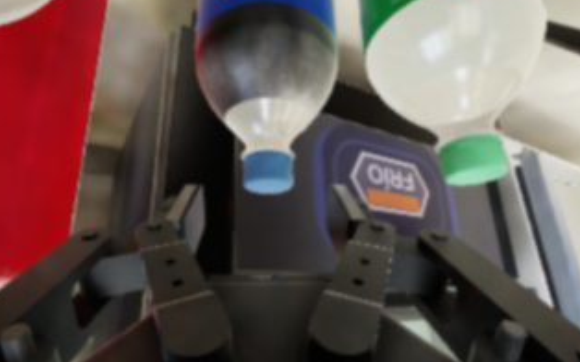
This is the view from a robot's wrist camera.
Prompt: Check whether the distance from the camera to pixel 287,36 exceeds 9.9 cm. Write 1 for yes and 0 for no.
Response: 1

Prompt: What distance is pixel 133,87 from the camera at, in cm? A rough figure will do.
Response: 68 cm

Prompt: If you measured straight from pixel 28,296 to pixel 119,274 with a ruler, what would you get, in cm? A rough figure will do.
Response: 3 cm

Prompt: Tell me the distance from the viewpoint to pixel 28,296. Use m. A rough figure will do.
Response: 0.08 m

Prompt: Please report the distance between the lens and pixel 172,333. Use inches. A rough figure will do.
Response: 2 in

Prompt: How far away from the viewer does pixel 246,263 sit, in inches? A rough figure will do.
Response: 13 in

